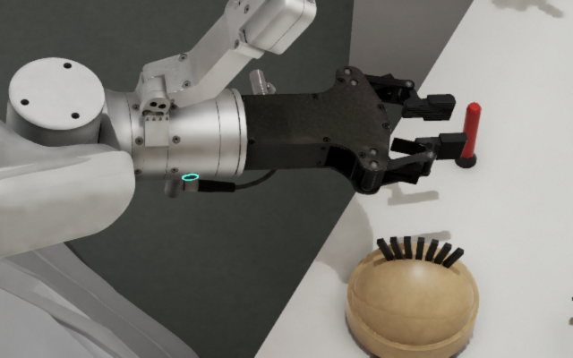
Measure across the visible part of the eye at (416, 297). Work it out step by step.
Physical span ≈ 8.8 cm
Edges: (346, 297), (478, 297)
Span in pixels = 478 − 346 = 132 px
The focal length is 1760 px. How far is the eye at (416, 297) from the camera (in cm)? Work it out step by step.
Depth = focal length × physical span / span in pixels = 1760 × 8.8 / 132 = 117.3 cm
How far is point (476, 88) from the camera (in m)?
1.318
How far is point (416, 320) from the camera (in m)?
1.135
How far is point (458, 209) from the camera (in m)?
1.247
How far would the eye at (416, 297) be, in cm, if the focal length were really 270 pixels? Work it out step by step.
Depth = focal length × physical span / span in pixels = 270 × 8.8 / 132 = 18.0 cm
